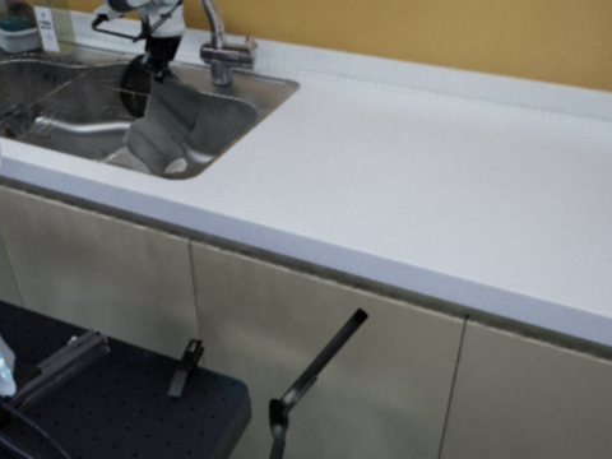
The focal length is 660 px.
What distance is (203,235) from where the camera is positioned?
1139 millimetres

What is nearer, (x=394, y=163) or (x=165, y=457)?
(x=165, y=457)

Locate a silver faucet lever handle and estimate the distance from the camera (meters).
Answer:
(249, 50), 1.397 meters

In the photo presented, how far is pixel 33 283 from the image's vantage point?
1.408 metres

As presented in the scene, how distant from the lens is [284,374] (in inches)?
47.87

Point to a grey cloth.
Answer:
(147, 133)

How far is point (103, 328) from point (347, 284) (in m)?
0.617

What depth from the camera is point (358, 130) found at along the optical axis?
51.03 inches

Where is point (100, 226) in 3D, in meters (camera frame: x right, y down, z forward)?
(-0.383, -0.006, 1.208)

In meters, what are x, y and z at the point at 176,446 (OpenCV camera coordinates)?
(-0.161, 0.271, 0.814)

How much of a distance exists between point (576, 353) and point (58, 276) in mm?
990

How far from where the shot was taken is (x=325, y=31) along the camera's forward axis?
1485mm

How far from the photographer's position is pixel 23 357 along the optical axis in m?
0.933

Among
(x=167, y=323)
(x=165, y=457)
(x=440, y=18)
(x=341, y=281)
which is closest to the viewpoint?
(x=165, y=457)

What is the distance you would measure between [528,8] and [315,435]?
36.37 inches

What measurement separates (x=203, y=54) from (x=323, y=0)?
0.953 ft

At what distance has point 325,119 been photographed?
1.338m

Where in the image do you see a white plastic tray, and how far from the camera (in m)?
(19, 42), 1.653 m

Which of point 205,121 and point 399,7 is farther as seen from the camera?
point 205,121

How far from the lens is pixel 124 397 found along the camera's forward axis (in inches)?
34.53
